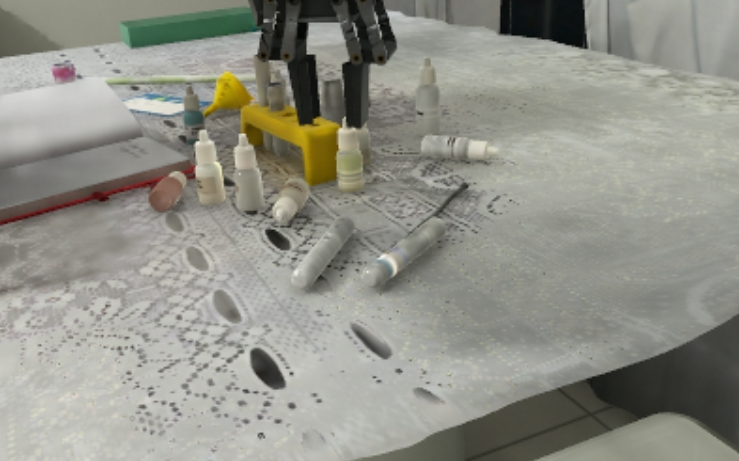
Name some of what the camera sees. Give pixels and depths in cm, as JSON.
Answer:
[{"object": "open notebook", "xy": [85, 158], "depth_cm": 80.1}, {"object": "white dropper bottle", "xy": [439, 142], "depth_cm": 76.4}, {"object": "long green box", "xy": [175, 31], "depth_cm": 155.4}, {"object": "yellow green dropper bottle", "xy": [350, 162], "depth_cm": 68.8}, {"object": "yellow funnel", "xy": [228, 95], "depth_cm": 97.4}]

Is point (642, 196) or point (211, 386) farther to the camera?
point (642, 196)

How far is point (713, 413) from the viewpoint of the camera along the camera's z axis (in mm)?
1351

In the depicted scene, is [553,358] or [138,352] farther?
[138,352]

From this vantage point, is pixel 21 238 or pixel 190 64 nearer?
pixel 21 238

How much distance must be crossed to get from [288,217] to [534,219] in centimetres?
19.9

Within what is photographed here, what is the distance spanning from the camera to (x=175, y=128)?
943mm

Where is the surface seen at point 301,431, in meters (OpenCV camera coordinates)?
(-0.035, 0.102, 0.388)

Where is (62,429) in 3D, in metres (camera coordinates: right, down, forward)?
(-0.162, 0.105, 0.398)

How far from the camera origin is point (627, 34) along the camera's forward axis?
1.320 m

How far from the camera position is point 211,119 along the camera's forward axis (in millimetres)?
975

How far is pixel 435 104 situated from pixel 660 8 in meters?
0.631

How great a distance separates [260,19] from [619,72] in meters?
0.529

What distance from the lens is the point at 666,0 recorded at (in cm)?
125.3

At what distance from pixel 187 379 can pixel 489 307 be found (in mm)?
194

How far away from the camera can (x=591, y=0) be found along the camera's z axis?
4.564 ft

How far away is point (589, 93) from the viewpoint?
0.983 m

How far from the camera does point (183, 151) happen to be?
0.852m
